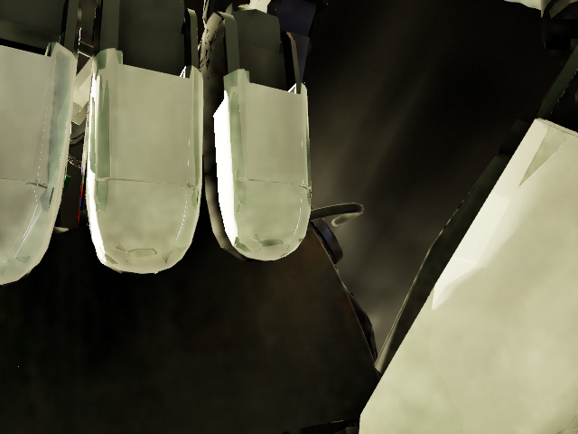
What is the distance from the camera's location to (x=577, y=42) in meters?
0.063

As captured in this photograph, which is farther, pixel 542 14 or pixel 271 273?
pixel 271 273

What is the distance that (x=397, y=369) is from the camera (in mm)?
56

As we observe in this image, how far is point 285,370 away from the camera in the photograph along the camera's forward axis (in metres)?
0.085

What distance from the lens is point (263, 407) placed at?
0.078 meters

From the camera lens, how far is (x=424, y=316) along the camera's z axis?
54mm

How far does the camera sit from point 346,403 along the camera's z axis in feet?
0.280

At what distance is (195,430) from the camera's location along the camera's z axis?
7.1 cm

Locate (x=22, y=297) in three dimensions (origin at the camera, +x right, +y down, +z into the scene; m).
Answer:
(-0.047, 0.014, 0.076)

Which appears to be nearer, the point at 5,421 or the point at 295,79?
the point at 5,421

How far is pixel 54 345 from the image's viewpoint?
0.072 m

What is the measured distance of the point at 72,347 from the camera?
73mm

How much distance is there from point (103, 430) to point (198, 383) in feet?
0.056

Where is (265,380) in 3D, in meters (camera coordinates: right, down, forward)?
(-0.005, 0.031, 0.082)

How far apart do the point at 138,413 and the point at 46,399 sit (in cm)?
1.4

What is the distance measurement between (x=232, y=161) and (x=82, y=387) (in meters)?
0.044

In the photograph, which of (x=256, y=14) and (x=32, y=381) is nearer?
(x=32, y=381)

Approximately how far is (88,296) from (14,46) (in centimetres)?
4.4

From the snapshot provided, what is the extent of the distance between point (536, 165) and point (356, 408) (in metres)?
0.060

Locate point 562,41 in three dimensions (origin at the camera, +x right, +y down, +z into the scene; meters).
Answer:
(0.043, -0.027, 0.067)
